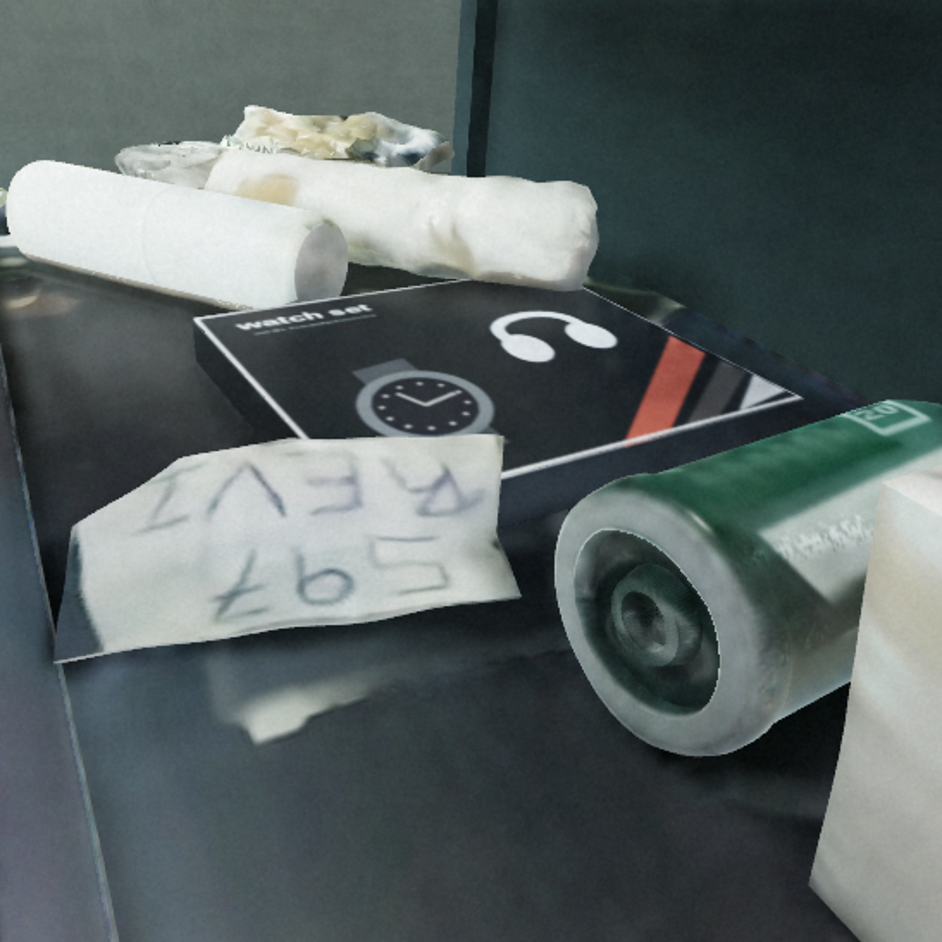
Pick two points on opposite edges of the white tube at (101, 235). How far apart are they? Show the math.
Actual size ≈ 6.6 cm
Endpoints: (93, 276), (113, 174)
Size in the image = √((113 − 93)² + (276 − 174)²) = 104 px
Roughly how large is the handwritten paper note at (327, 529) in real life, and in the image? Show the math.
Actual size ≈ 14.2 cm
Endpoints: (67, 565), (497, 507)
Size in the image = √((497 − 67)² + (565 − 507)²) = 434 px
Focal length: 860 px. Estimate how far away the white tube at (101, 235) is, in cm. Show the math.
Distance from the camera = focal length × actual size / size in the image = 860 × 6.6 / 104 = 54.6 cm
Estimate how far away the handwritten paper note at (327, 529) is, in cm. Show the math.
Distance from the camera = focal length × actual size / size in the image = 860 × 14.2 / 434 = 28.1 cm
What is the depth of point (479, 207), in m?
0.514
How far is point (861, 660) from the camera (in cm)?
17.4
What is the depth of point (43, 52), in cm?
164.7
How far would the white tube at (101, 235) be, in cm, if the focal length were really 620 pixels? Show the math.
Distance from the camera = focal length × actual size / size in the image = 620 × 6.6 / 104 = 39.3 cm
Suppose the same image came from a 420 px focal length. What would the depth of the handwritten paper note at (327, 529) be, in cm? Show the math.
Distance from the camera = focal length × actual size / size in the image = 420 × 14.2 / 434 = 13.7 cm
